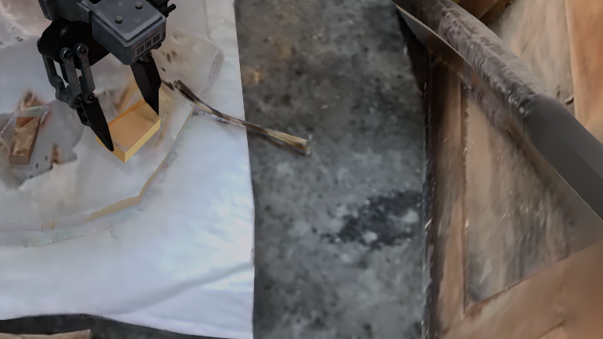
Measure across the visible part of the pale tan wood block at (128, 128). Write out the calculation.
Physical span: about 3.2 cm
Edge pixels: (116, 116), (143, 143)
Span in pixels = sqrt((143 - 116)^2 + (143 - 116)^2) = 38 px
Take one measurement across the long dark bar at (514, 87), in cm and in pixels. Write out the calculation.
Physical span: about 3.2 cm
Edge pixels: (499, 102), (531, 71)
Span in pixels = sqrt((531 - 499)^2 + (102 - 71)^2) = 45 px
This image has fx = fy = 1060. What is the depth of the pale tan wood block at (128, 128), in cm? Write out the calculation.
Distance from the camera = focal length * physical span / span in pixels = 1060 * 3.2 / 38 = 89.3 cm
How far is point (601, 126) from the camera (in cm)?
74.7
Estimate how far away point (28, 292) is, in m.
0.884
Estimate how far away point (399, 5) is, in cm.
104.0
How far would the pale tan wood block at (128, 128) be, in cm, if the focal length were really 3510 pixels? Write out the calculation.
Distance from the camera = focal length * physical span / span in pixels = 3510 * 3.2 / 38 = 295.6 cm
